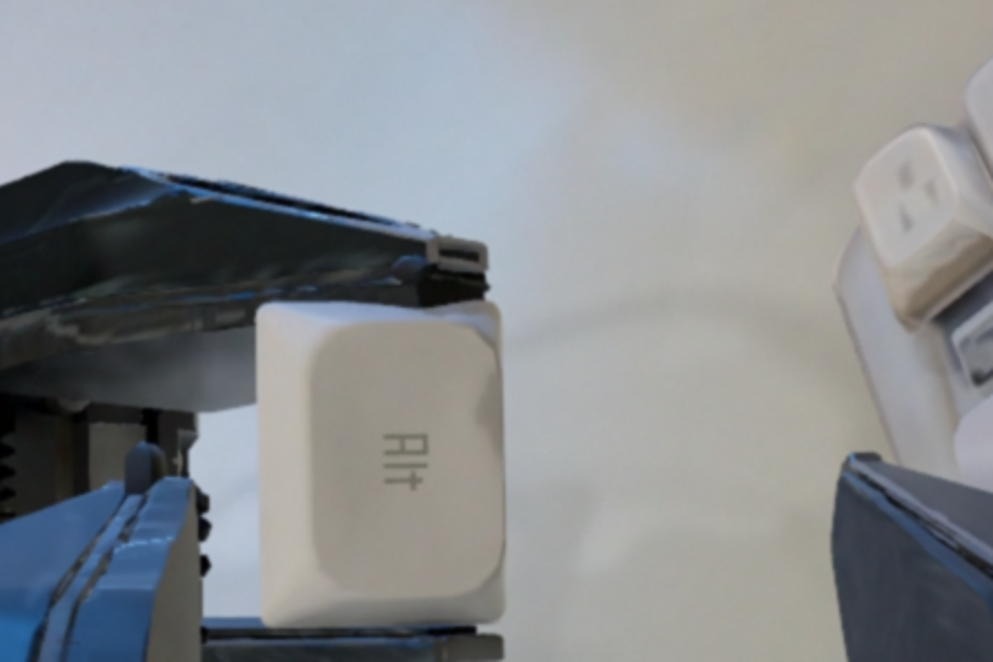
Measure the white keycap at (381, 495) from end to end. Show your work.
Real size: about 2.2 cm
Endpoints: (379, 305), (384, 626)
Size in the image = sqrt((384 - 379)^2 + (626 - 305)^2) = 321 px
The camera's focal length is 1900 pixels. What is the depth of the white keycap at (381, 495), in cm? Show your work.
Distance from the camera = focal length * real size / size in the image = 1900 * 2.2 / 321 = 13.0 cm
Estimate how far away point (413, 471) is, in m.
0.130
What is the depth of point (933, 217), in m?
0.239
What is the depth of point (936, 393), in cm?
24.1
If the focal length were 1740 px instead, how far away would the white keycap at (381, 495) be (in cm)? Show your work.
Distance from the camera = focal length * real size / size in the image = 1740 * 2.2 / 321 = 11.9 cm
